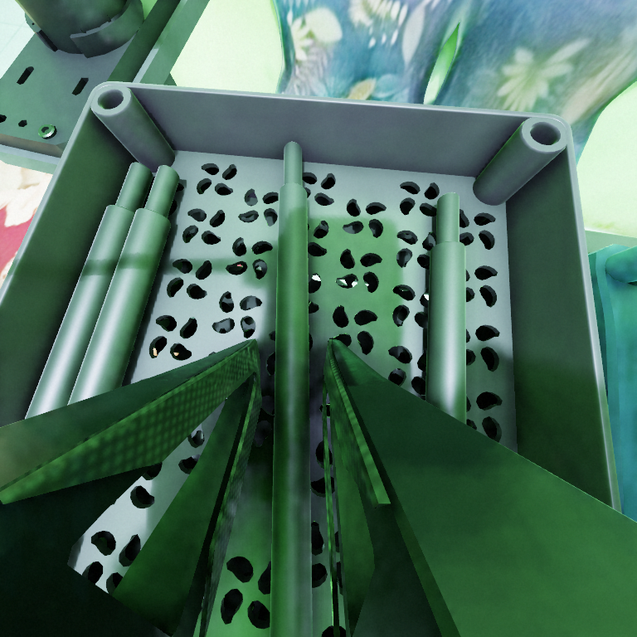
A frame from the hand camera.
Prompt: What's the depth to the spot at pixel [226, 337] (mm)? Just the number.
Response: 84

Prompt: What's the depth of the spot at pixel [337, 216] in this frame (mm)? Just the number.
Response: 94

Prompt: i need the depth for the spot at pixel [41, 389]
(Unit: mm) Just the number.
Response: 70

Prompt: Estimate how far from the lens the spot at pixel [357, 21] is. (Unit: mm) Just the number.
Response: 377

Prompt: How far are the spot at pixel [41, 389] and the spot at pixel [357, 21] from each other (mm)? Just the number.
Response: 641

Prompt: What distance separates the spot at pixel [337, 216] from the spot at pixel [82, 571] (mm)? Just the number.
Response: 153

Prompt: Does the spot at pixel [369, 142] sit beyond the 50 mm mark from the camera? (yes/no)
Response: yes

